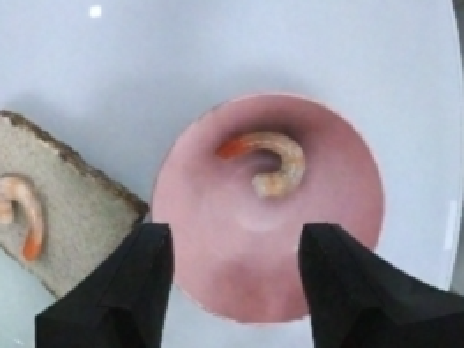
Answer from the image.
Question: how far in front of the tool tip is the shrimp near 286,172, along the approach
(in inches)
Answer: ~3.1 in

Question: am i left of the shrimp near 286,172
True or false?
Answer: True

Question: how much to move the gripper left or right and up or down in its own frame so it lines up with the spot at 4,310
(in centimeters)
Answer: Left 20.3 cm, then down 12.7 cm

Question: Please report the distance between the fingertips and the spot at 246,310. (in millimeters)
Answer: ~78 mm

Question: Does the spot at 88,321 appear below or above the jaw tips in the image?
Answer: Below

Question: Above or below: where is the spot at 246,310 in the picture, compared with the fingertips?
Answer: Below

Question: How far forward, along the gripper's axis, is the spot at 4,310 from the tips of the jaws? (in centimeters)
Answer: ~5.1 cm

